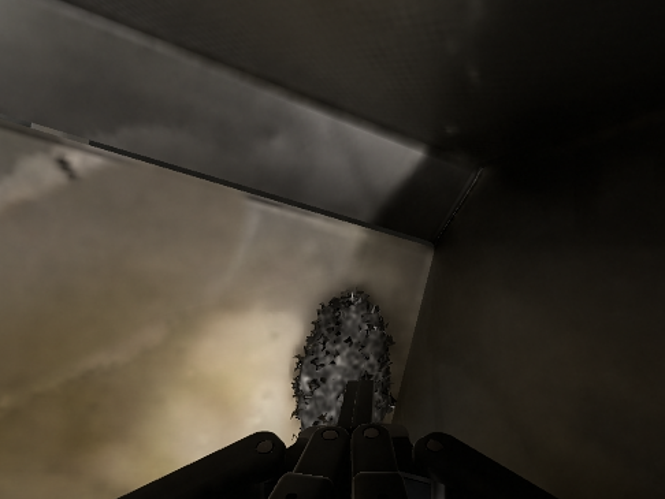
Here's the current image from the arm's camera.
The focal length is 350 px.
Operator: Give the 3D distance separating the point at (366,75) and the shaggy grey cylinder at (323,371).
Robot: 0.147 meters
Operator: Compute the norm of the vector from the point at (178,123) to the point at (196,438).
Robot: 0.161 meters
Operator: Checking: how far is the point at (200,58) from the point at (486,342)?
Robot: 0.181 meters
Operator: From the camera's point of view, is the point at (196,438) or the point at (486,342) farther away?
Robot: the point at (196,438)
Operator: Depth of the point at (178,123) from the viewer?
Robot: 0.174 meters
